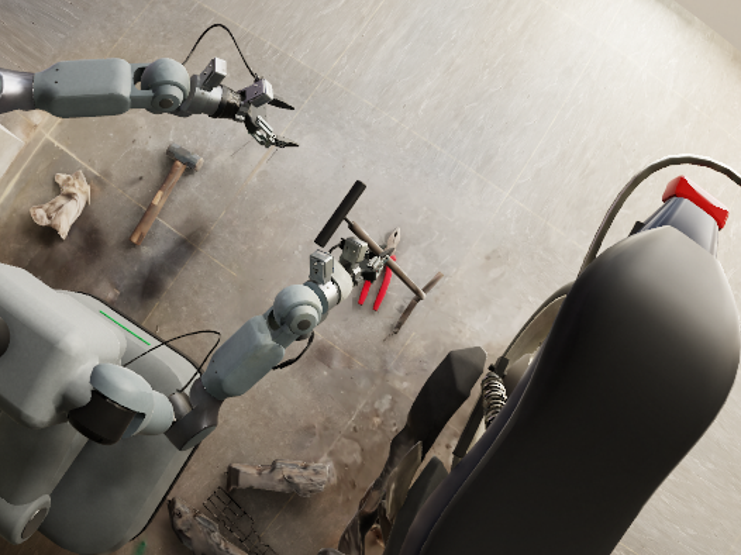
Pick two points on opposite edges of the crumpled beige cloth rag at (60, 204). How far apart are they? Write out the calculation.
Actual size: about 19.5 cm
Edge pixels: (45, 226), (83, 173)
Apparent size = sqrt((83 - 45)^2 + (226 - 173)^2) = 65 px
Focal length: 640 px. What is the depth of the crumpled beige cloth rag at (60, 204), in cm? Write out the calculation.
Distance from the camera = focal length * actual size / apparent size = 640 * 19.5 / 65 = 192.0 cm
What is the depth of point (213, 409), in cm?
129.7
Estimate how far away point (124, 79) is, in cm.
113.2
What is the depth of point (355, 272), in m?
1.320
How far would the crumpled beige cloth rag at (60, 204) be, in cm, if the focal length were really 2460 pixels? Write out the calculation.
Distance from the camera = focal length * actual size / apparent size = 2460 * 19.5 / 65 = 738.0 cm
